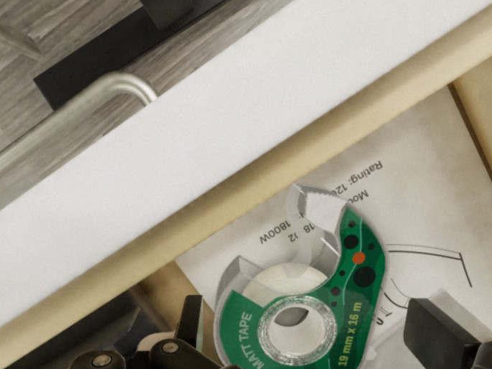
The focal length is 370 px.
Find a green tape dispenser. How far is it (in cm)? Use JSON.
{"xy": [262, 293], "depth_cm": 15.9}
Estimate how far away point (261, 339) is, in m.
0.165
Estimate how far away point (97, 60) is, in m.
0.724
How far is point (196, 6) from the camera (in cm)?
70.3
